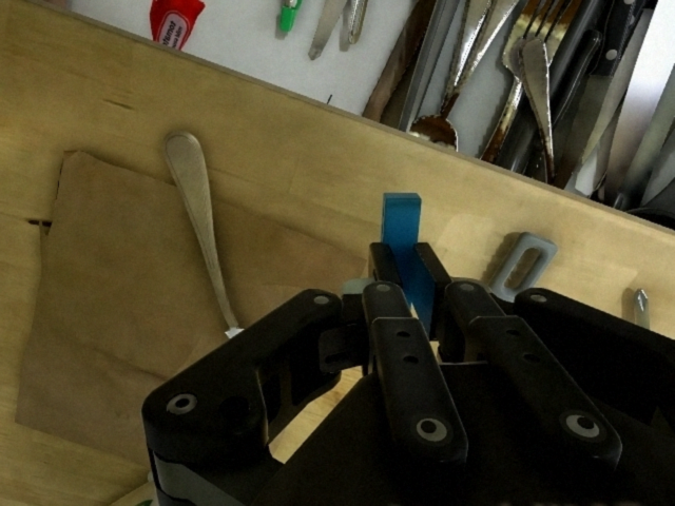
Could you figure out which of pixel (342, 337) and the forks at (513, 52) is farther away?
The forks at (513, 52).
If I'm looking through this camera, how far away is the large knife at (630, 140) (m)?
0.373 m.
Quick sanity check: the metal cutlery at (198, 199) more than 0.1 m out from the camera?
Yes.
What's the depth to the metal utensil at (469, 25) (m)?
0.348 m.
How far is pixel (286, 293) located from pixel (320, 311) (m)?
0.137 m.
